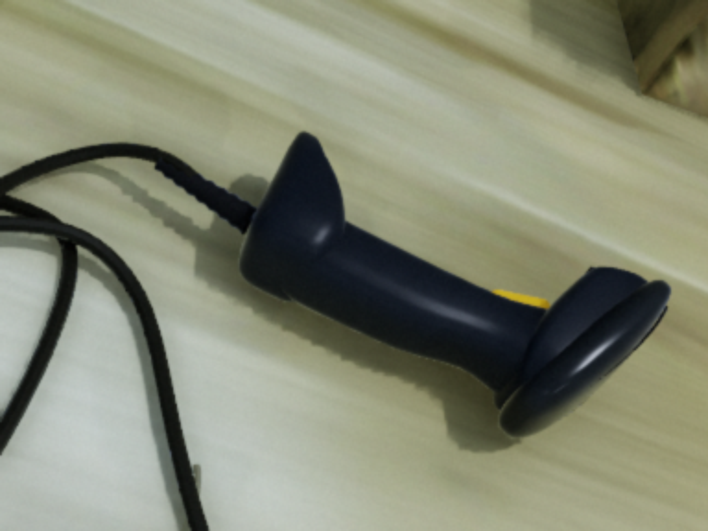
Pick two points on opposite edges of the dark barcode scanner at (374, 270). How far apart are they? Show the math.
Real size ≈ 17.8 cm
Edges: (186, 192), (615, 371)
Size in the image = √((615 - 186)² + (371 - 192)²) = 465 px
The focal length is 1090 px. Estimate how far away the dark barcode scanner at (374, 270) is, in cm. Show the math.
Depth = focal length · real size / size in the image = 1090 · 17.8 / 465 = 41.7 cm
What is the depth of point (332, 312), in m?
0.42
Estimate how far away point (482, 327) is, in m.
0.42
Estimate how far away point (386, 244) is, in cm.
42.4
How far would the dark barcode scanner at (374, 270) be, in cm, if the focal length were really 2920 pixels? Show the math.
Depth = focal length · real size / size in the image = 2920 · 17.8 / 465 = 111.8 cm
